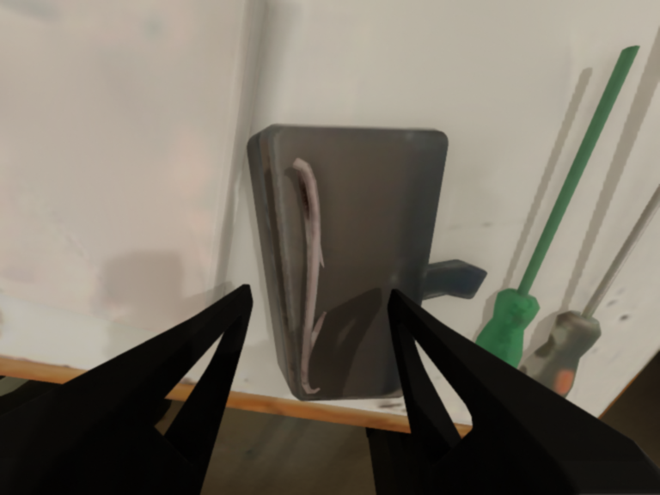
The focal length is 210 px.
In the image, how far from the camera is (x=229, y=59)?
0.091 metres

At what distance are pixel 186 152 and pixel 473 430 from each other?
0.488 feet

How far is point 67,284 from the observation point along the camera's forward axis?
0.131 metres

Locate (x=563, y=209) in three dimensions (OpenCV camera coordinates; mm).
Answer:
(125, -21, 114)

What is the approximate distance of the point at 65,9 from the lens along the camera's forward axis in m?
0.087

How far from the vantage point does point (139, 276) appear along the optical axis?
0.127 meters

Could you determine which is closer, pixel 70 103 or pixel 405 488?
pixel 70 103

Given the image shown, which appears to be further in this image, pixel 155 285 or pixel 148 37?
pixel 155 285

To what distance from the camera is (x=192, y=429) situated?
74 mm

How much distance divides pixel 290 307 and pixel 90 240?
0.396 feet

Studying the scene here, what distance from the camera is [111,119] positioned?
3.95 inches

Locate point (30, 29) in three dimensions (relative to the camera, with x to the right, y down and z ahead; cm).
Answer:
(-12.6, -9.2, 8.9)

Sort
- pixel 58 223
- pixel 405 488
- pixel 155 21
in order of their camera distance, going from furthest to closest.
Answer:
pixel 405 488
pixel 58 223
pixel 155 21

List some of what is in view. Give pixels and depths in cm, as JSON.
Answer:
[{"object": "green screwdriver", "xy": [509, 314], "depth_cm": 13.5}]

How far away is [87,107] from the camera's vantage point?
9.9cm

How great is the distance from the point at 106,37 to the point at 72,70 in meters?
0.022

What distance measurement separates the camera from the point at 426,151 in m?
0.094

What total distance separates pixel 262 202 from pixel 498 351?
0.177 m
